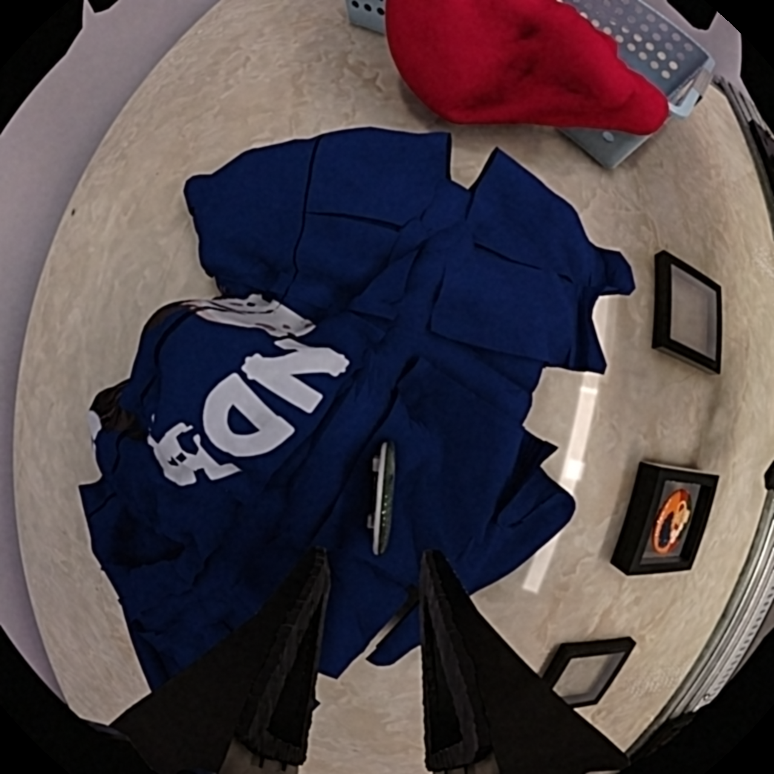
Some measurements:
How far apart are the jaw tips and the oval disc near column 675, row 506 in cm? roughly 19.3 centimetres
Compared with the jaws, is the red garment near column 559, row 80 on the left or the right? right
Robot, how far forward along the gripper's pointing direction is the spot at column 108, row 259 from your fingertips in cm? roughly 13.7 centimetres
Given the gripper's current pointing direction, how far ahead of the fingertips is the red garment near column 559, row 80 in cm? roughly 8.9 centimetres
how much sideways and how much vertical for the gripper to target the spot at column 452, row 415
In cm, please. right 2.8 centimetres, up 1.9 centimetres
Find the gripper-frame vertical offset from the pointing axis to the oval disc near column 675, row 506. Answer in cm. down 4.4 centimetres
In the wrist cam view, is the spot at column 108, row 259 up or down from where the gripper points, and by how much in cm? up 9.5 centimetres
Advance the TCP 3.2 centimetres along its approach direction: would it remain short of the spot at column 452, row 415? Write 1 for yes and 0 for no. 1
